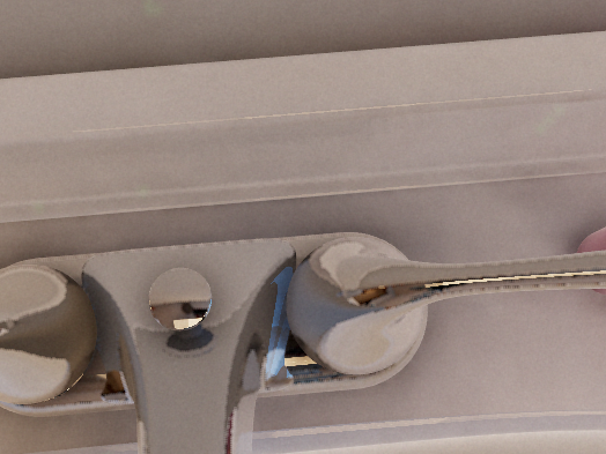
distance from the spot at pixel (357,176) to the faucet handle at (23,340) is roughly 11.8cm
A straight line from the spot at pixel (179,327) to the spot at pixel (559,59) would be 12.7cm long.
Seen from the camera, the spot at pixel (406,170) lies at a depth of 26.6cm.
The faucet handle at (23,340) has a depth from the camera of 21.2cm.
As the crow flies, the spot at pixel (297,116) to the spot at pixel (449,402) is 11.0cm.
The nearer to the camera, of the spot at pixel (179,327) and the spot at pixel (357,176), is the spot at pixel (179,327).
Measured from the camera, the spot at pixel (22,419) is 25.8cm away.
